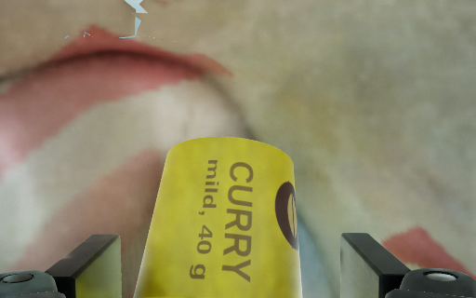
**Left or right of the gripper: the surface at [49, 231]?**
left

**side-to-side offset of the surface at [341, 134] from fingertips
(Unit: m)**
right: 0.031

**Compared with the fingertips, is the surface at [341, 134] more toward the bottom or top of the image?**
top

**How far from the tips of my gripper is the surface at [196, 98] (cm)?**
6.3

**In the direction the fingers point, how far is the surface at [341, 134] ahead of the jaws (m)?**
0.011

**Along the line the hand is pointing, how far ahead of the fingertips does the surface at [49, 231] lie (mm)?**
18

